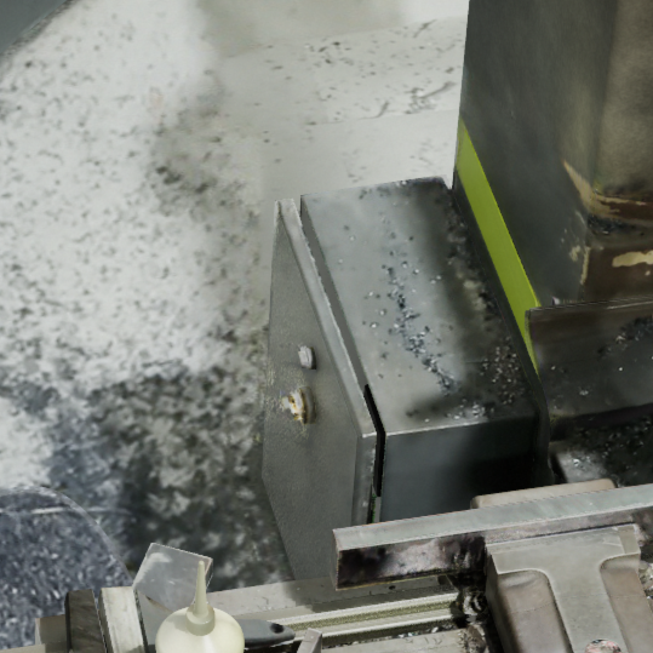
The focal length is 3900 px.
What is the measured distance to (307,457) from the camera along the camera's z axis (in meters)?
4.577

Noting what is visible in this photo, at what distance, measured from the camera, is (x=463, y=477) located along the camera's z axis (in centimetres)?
436.6

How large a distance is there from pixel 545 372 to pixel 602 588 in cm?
42.8

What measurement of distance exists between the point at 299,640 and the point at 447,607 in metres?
0.154

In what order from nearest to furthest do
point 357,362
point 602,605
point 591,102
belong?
point 602,605, point 591,102, point 357,362

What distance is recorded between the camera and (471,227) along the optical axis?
4503 millimetres

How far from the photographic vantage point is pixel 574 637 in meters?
3.695

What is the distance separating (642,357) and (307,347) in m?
0.501

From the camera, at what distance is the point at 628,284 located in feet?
13.493

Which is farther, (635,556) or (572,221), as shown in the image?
(572,221)

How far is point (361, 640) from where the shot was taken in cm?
382.6

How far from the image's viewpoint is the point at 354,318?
440.3 cm

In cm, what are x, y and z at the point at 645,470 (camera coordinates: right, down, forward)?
(33.2, 15.0, 406.3)

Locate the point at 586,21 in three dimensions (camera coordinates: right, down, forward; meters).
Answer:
(0.263, -0.308, 3.937)

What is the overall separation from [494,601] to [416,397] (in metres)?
0.580

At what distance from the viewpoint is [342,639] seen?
3.818m

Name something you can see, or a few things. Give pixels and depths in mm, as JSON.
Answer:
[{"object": "flat brush", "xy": [130, 626], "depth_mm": 3739}, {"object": "grey cabinet", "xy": [326, 425], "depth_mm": 4439}]

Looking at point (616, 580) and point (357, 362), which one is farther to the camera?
point (357, 362)
